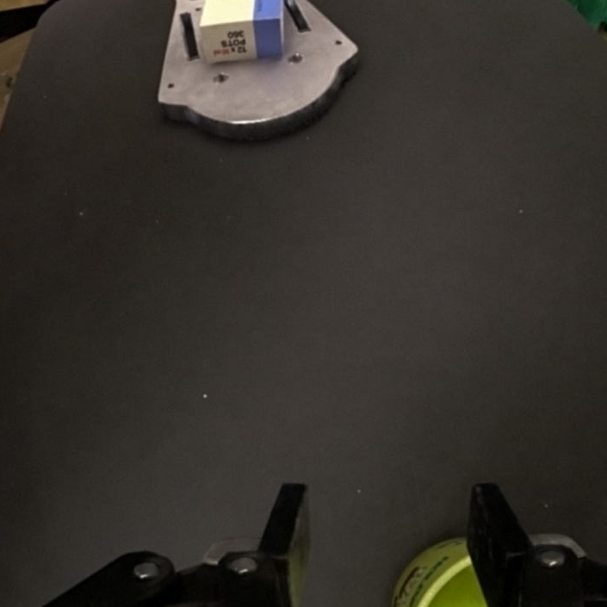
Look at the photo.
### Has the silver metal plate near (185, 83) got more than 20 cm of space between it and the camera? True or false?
true

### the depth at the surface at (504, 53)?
42.6 cm

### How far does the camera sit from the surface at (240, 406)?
30.3 cm

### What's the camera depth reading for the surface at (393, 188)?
36.2 cm

